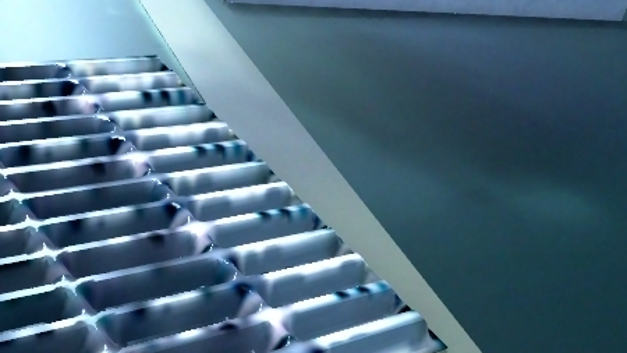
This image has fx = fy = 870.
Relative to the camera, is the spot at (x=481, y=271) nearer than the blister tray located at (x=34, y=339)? no
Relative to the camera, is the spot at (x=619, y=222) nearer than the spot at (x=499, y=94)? yes
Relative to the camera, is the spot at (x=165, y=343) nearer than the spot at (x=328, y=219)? yes
